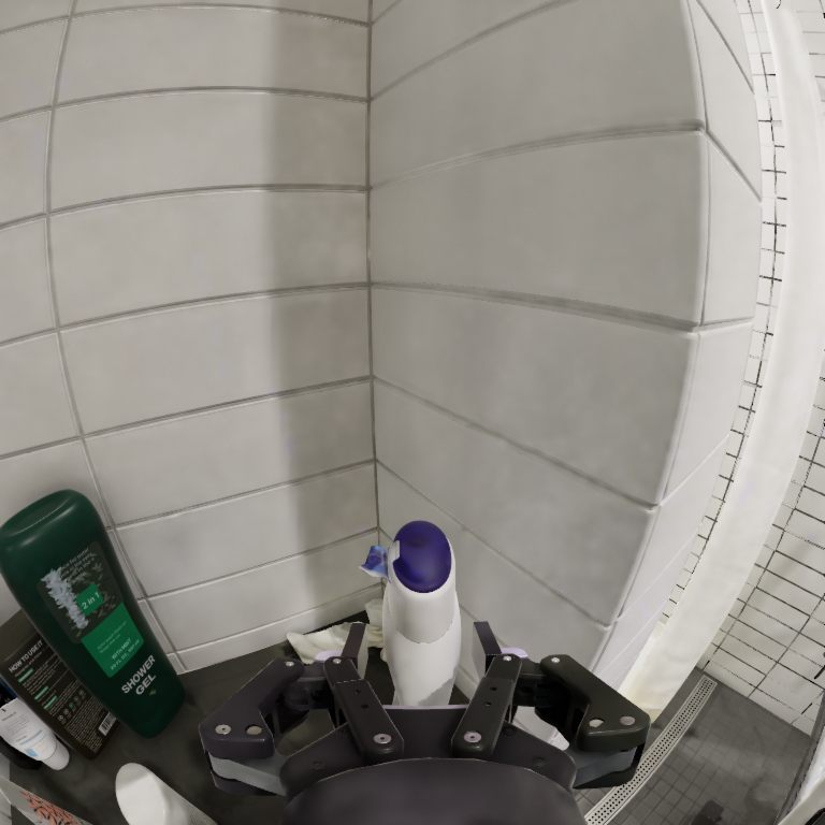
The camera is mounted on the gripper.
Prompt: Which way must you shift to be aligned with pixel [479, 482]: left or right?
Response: right

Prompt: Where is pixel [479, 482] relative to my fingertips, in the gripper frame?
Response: right 3.6 cm; up 7.6 cm; forward 4.7 cm

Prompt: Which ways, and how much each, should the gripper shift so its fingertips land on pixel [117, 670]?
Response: left 21.6 cm; down 7.0 cm; forward 1.9 cm

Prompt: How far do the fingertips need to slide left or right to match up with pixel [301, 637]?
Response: left 11.4 cm

